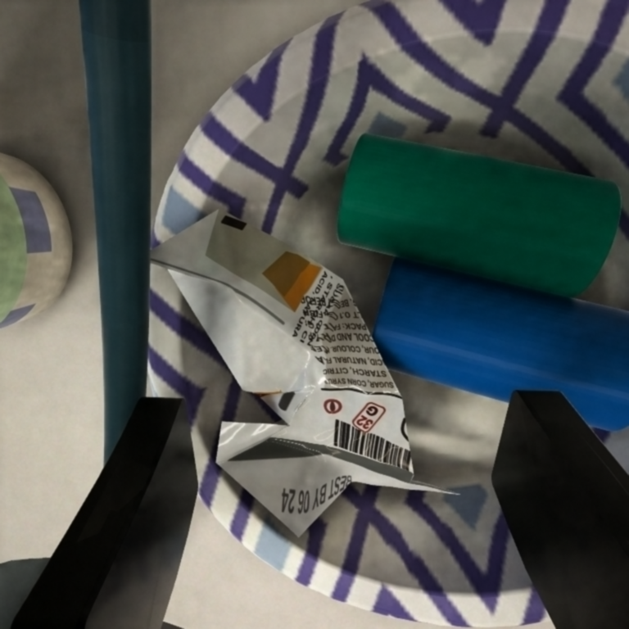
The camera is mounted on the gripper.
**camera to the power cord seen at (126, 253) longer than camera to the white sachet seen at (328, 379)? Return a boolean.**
false

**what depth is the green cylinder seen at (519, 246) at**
0.102 m

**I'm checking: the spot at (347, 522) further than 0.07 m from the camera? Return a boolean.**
true

